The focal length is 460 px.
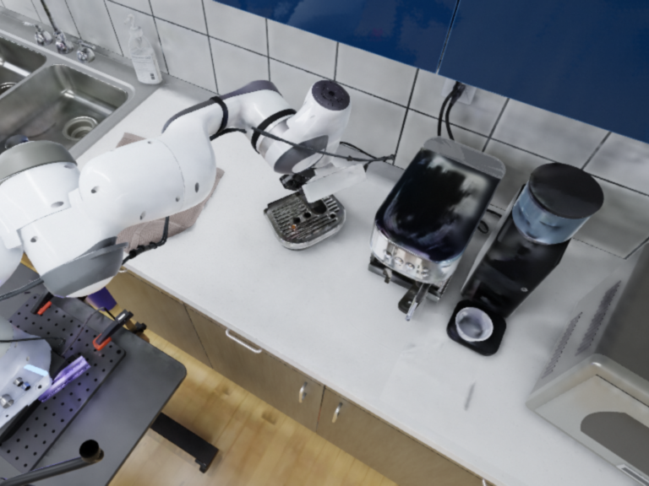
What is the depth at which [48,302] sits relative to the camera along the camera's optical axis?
1.081 meters

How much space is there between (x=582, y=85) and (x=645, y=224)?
2.238 ft

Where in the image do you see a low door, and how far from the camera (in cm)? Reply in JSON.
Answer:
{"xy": [248, 371], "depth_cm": 143.4}

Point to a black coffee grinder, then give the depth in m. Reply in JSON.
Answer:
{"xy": [516, 267], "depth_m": 0.923}

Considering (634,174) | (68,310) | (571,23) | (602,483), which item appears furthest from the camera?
(68,310)

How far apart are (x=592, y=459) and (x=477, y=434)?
213mm

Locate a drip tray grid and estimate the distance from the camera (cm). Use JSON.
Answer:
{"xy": [294, 238], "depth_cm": 110.3}

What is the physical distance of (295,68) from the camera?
121.7 centimetres

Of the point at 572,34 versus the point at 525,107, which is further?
the point at 525,107

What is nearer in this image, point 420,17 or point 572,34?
point 572,34

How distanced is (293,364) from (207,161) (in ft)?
1.760

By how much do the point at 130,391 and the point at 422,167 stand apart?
0.792 metres

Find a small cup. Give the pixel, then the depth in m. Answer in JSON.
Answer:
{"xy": [478, 326], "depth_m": 1.032}

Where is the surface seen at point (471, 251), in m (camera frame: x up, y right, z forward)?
(-0.020, 0.358, 1.163)

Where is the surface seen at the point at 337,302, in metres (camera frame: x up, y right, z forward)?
(-0.138, 0.028, 1.062)

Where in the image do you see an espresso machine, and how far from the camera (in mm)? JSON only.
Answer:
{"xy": [417, 240], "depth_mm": 800}

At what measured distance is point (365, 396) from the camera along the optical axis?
94.8 centimetres

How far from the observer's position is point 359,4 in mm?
601

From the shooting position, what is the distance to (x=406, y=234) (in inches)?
31.70

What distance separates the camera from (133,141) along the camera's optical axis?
1.311 metres

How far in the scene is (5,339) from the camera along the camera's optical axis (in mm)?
830

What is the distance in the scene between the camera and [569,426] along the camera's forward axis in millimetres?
880
